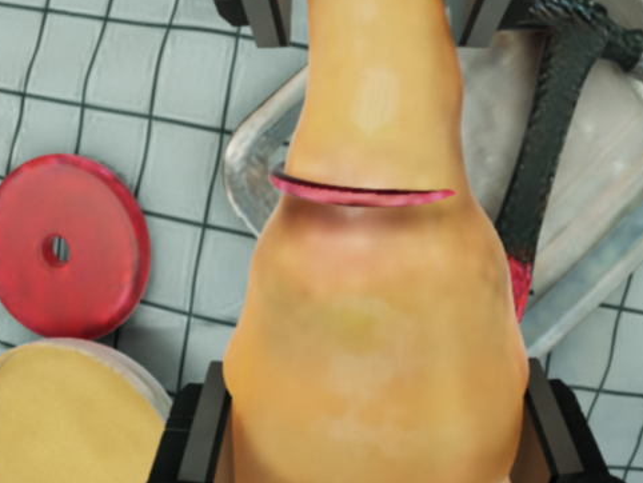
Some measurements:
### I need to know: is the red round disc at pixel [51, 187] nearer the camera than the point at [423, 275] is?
Nope.

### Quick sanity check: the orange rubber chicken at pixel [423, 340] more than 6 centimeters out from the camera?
Yep.

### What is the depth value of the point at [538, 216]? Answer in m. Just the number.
0.255

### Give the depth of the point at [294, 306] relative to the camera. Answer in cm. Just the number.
10.8

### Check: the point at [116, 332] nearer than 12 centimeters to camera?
Nope.

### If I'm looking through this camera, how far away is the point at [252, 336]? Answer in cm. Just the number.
11.7

